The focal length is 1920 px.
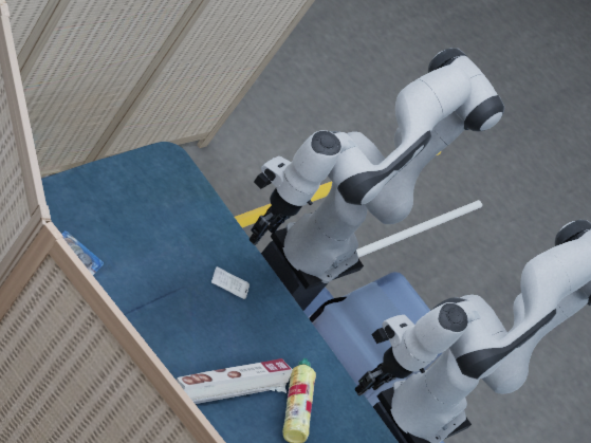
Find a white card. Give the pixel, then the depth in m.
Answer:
[227, 281], 4.732 m

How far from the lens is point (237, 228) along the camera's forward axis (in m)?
4.863

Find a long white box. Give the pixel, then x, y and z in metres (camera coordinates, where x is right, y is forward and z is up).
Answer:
(244, 385), at (-0.120, 4.525, -0.387)

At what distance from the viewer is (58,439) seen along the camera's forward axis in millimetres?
3399

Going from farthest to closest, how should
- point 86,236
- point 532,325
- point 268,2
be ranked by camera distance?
point 268,2, point 86,236, point 532,325

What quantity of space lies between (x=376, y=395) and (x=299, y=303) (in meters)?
0.375

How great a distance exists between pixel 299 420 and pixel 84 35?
122.4 cm

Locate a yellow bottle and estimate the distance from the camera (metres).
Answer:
[302, 398], 4.551 metres

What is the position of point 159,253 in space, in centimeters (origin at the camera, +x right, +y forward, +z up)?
(-33.3, 468.3, -7.8)

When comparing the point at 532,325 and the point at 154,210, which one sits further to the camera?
the point at 154,210

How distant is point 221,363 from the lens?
457.3cm

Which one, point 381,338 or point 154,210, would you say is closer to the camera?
point 381,338

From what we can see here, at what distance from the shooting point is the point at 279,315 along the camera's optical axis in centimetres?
475.7

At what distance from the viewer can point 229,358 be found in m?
4.594

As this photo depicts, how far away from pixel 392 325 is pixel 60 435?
1.050 m

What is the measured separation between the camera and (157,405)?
319.7cm

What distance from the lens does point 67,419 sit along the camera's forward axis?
3.364 meters

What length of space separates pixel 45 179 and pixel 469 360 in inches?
45.94

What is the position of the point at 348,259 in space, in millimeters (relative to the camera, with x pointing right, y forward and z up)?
(137, 4960, -99)

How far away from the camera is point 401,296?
4.964 meters
